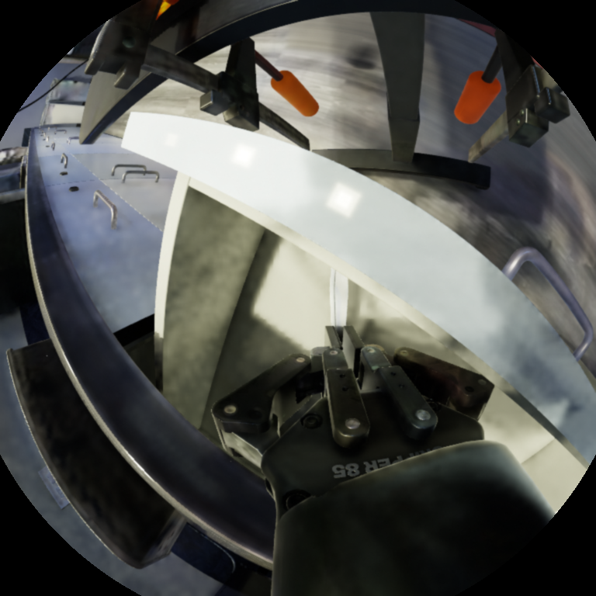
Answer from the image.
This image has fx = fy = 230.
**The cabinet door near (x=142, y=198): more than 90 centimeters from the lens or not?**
no

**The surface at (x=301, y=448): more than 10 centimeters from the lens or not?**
no

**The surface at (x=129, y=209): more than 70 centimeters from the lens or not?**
no

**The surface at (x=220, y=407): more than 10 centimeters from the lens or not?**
no

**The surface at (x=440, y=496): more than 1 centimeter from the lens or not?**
yes

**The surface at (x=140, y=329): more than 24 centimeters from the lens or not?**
no

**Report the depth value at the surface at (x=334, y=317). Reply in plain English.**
Estimated at 16.0 centimeters.

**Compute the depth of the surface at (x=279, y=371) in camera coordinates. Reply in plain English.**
It's 10.5 centimeters away.

